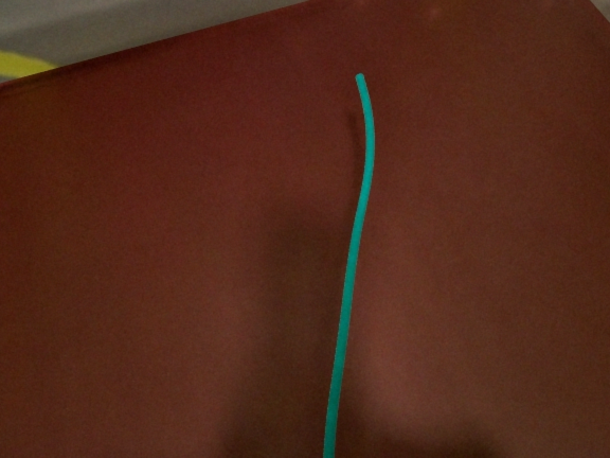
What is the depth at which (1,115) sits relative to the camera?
19.7 centimetres

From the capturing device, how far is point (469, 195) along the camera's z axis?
17.1cm

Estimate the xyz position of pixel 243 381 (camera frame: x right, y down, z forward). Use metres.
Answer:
(-0.018, 0.043, 0.148)

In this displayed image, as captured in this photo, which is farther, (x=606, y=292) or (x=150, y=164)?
(x=150, y=164)

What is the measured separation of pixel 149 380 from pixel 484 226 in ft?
0.371

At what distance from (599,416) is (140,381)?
130 millimetres

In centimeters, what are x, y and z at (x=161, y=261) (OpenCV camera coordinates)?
(-4.5, 1.0, 16.7)

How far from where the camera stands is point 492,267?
0.522 feet

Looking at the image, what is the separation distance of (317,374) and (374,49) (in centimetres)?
12.8

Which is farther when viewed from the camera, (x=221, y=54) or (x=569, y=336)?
(x=221, y=54)

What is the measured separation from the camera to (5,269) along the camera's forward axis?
16.9 centimetres

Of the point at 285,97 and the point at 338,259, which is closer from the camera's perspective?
the point at 338,259

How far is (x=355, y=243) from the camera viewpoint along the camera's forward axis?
0.125 m

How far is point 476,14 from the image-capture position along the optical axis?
8.22 inches

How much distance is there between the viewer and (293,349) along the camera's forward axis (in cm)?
15.2

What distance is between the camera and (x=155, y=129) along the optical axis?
0.624 ft

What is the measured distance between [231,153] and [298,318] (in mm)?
65
